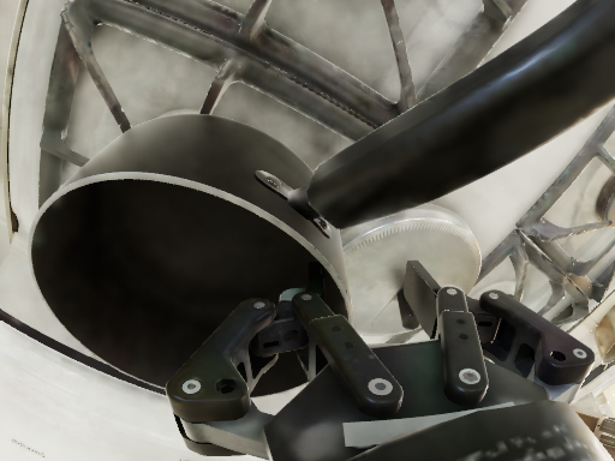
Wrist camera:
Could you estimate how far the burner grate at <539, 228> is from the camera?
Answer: 0.242 metres
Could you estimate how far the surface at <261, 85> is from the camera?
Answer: 0.179 metres
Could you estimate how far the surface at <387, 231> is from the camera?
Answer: 0.219 metres
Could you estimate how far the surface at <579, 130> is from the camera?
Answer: 0.196 metres
